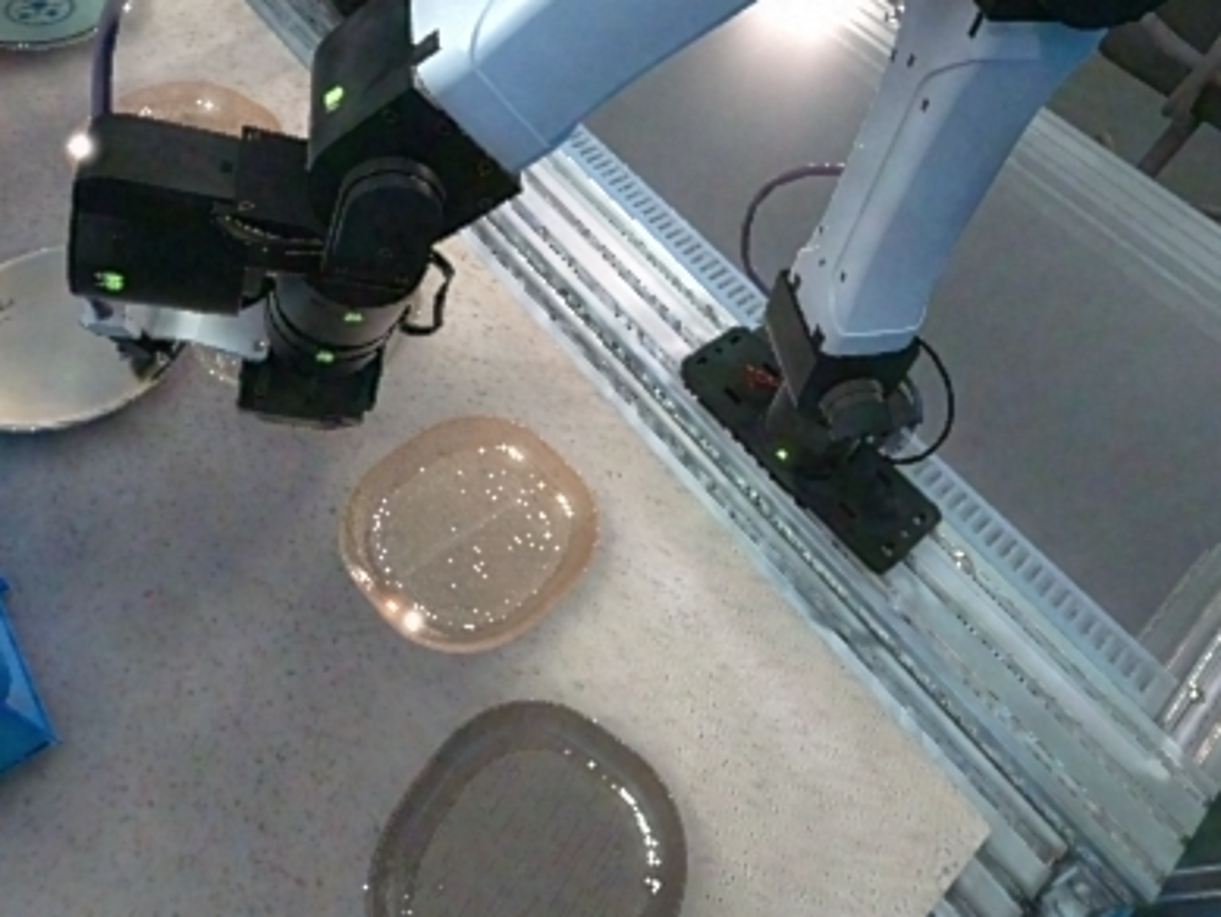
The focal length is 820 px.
Edge to edge, how wide is the clear pinkish plate at 425,551?
a: 7 cm
b: 14 cm
c: 31 cm
d: 67 cm
Answer: b
camera to the clear pinkish plate at 425,551 distance pls
a: 49 cm
b: 27 cm
Answer: a
